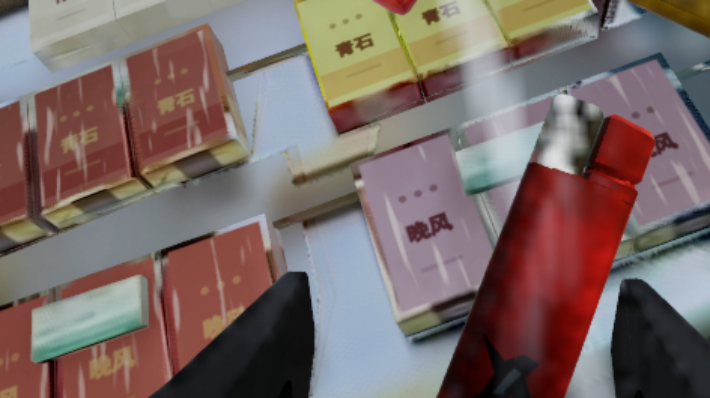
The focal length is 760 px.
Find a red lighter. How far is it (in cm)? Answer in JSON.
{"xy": [512, 347], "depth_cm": 14.8}
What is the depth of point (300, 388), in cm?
10.3
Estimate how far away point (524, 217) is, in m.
0.154
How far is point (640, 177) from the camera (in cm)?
15.5
